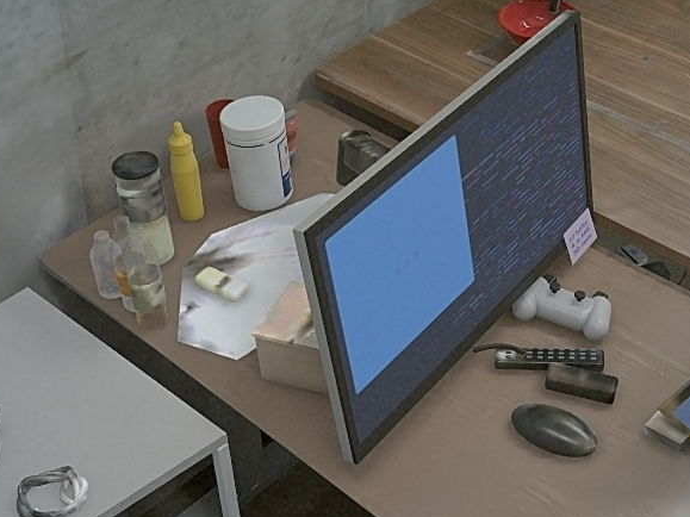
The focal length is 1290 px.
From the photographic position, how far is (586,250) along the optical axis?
222.8 centimetres

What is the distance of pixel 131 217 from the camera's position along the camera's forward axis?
218.6 cm

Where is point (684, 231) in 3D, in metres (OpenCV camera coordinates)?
(0.574, -0.045, 2.167)

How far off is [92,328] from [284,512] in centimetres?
65.5

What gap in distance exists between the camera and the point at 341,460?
189.4 cm

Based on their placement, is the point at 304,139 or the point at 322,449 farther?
the point at 304,139

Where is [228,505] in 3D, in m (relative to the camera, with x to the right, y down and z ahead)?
(-0.184, 0.391, 2.054)

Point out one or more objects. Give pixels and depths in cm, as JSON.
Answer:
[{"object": "clear bottle", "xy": [150, 292], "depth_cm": 207.7}, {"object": "dark rectangular block", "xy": [597, 392], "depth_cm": 193.8}, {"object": "beige box", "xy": [303, 372], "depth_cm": 198.4}, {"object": "monitor", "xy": [424, 213], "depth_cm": 179.1}]

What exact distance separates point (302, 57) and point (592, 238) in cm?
75.7

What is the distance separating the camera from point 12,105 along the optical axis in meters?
2.15

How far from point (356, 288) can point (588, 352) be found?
48.5 cm

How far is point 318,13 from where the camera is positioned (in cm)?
259.0

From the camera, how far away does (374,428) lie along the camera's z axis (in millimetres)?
1826

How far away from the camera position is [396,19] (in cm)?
277.2

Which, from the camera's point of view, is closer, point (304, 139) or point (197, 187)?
point (197, 187)

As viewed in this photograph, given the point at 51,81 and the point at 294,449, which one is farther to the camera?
the point at 51,81

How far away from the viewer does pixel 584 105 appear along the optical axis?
207.5cm

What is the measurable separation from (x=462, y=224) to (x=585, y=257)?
0.42 m
